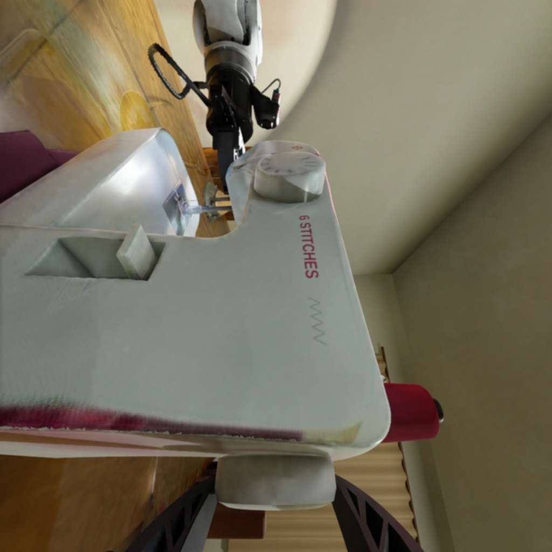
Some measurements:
direct distance the white sewing machine seen at [227, 344]–the point at [123, 217] ... 7.2 in.
sensor-to-white sewing machine seen at [227, 344] distance ... 4.0 in.
the point at [297, 316] depth (from camera) ... 4.6 in.
the point at [123, 217]-the point at [248, 118] closer to camera ... The point at [123, 217].
distance from camera to the point at [105, 171] ... 8.1 in.
which farther the point at [249, 521] or the point at [66, 413] ... The point at [249, 521].
